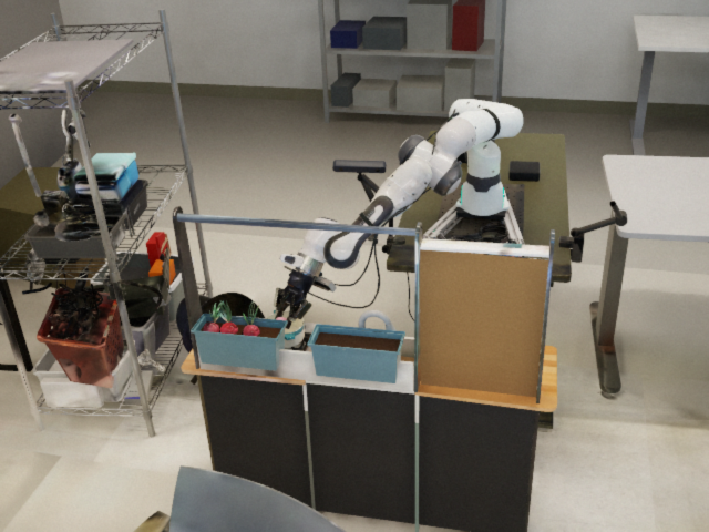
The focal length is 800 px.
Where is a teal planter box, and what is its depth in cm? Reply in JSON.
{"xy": [347, 359], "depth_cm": 224.0}
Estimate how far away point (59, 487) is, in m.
2.818
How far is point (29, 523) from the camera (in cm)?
267.9
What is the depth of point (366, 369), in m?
2.246
